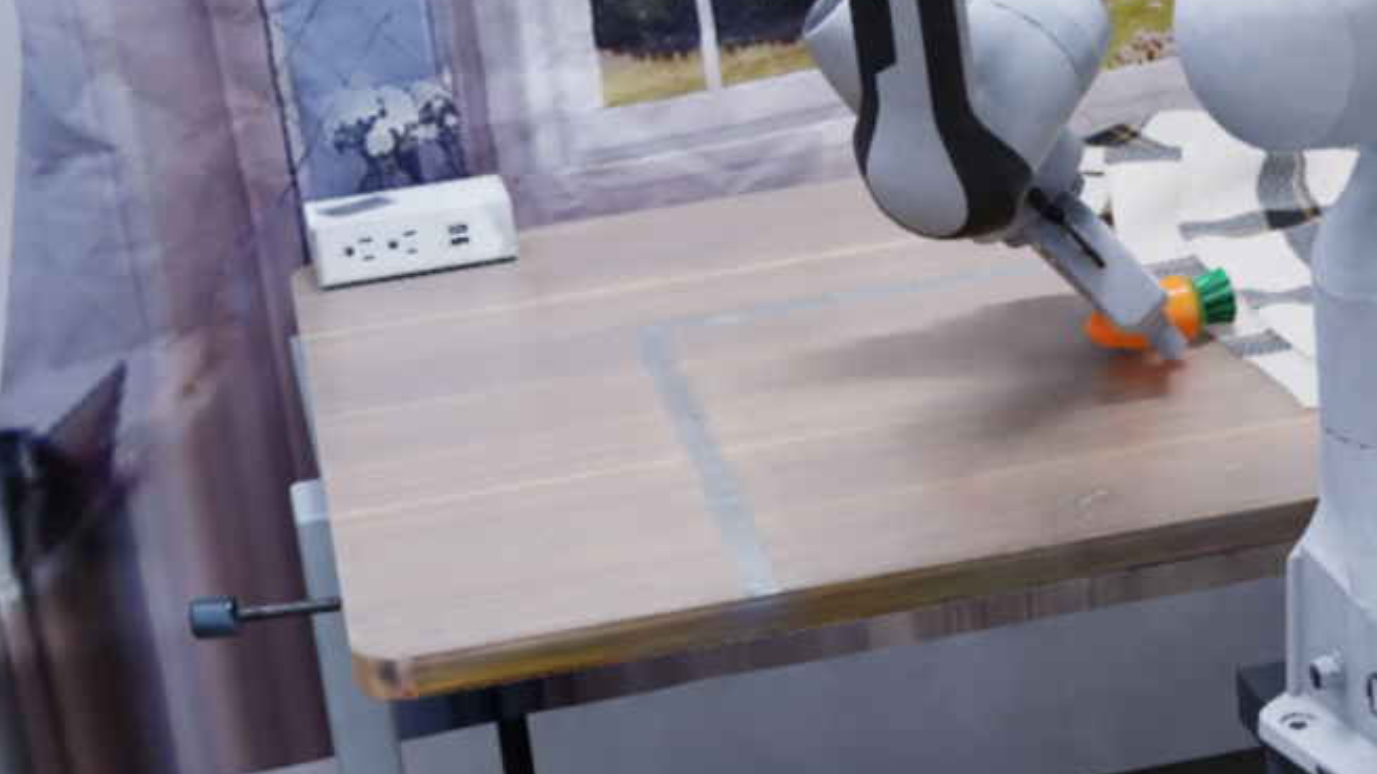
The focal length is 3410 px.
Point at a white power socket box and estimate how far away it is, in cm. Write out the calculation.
Pixel: (429, 240)
Endpoints: (311, 248), (512, 215)
Apparent size = sqrt((512 - 311)^2 + (248 - 215)^2) = 204 px
Real size ≈ 14.0 cm
Distance = focal length * real size / apparent size = 3410 * 14.0 / 204 = 234.0 cm
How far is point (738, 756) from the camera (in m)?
3.392
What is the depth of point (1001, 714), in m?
3.439
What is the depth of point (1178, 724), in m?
3.487
